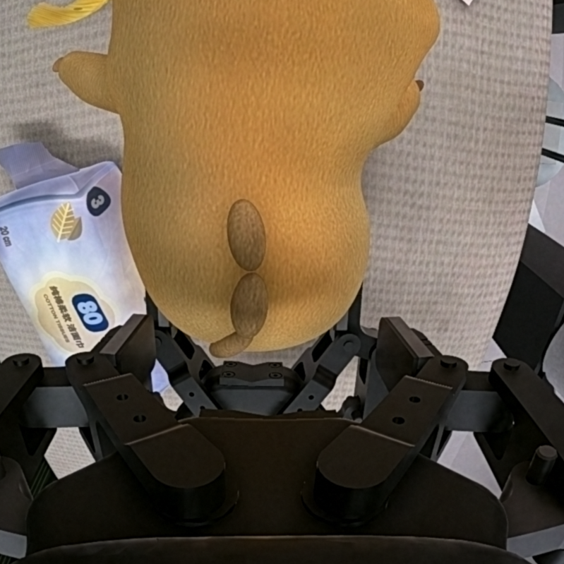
> quick check: the yellow feather shuttlecock toy located at (73, 13) or the yellow plush toy located at (238, 163) closer to cam? Tell me briefly.
The yellow plush toy, by the look of it.
> Find the depth of the point at (98, 151). Roughly is fine. Tell me briefly.
Looks like 30cm.
> What's the distance between the point at (98, 146) and the yellow plush toy located at (238, 163)? Roughly is fine. Tell me briefly.
About 25cm apart.
> Depth check: is the point at (308, 76) in front of the point at (476, 110) from the camera's point of view? Yes or no?
Yes
> For this image, determine the depth of the point at (260, 458). Roughly is fine. Tell me briefly.
Its depth is about 7cm.
> Say whether the point at (163, 388) sits closer to the lens than the point at (334, 142) does. Yes or no?
No
